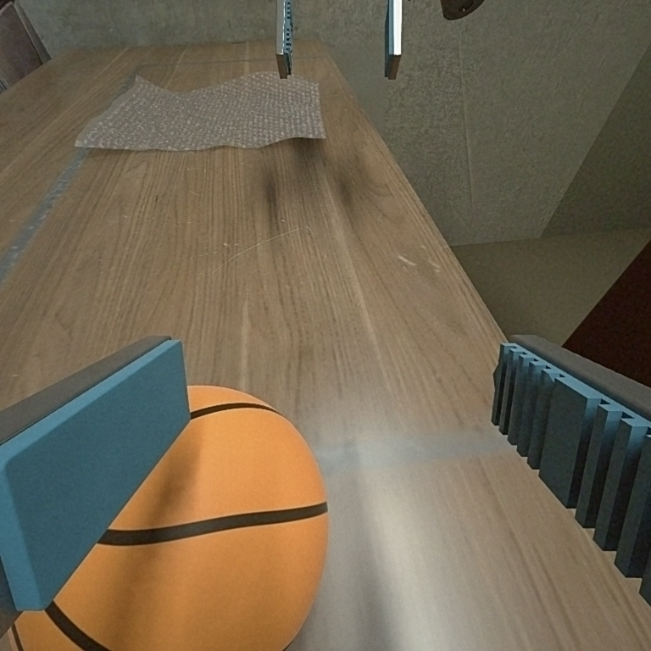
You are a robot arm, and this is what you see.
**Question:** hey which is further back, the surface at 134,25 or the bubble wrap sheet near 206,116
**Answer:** The surface at 134,25

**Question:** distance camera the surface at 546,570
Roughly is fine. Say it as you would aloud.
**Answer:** Nineteen centimetres

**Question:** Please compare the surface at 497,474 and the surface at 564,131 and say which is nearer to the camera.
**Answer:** The surface at 497,474

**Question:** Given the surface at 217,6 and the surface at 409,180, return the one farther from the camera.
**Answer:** The surface at 409,180

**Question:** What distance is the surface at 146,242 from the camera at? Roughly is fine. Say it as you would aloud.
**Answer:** Thirty-nine centimetres

